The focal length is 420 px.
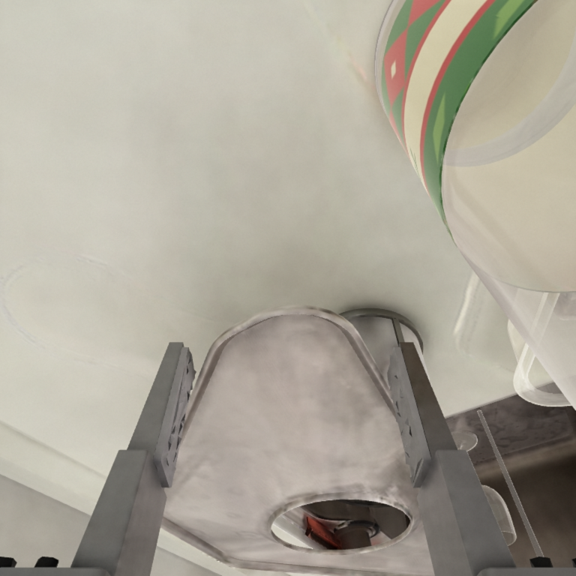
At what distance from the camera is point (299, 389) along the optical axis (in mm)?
144

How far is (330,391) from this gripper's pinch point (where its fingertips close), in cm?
1.8

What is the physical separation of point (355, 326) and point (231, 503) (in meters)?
0.12

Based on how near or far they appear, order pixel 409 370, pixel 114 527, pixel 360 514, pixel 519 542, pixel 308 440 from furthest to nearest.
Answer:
1. pixel 519 542
2. pixel 360 514
3. pixel 308 440
4. pixel 409 370
5. pixel 114 527

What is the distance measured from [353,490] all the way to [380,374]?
7.1 cm

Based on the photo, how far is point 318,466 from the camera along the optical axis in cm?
17.0

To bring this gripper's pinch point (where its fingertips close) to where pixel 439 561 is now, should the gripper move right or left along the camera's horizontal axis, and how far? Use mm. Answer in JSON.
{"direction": "right", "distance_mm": 35}

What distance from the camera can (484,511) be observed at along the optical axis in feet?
0.30

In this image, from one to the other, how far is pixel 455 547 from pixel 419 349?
0.19 meters

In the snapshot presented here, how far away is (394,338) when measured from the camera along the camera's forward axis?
256 mm

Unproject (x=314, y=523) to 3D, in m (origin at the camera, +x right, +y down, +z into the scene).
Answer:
(0.034, 0.301, 0.539)

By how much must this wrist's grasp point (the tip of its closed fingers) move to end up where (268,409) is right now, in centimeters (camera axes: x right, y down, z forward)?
(-0.8, 1.9, 1.2)

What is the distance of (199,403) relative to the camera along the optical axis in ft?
0.50

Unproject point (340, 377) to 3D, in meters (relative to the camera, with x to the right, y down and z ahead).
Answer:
(0.018, 0.030, 0.142)

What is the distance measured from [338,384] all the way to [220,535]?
0.463 feet

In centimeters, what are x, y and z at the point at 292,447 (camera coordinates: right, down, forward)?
(0.2, 6.2, 16.4)

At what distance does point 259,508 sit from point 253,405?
73mm

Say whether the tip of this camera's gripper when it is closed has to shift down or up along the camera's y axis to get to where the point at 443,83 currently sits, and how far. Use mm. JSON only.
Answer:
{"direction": "up", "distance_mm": 69}

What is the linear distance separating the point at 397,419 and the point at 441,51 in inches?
3.90

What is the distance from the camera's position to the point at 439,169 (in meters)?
0.09

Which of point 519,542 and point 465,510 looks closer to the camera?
point 465,510

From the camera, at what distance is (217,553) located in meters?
0.25

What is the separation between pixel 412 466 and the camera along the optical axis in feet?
0.38

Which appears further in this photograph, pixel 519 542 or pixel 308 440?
pixel 519 542

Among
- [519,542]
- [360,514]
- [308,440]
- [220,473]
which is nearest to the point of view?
[308,440]

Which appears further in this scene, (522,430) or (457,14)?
(522,430)

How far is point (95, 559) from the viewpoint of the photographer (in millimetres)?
83
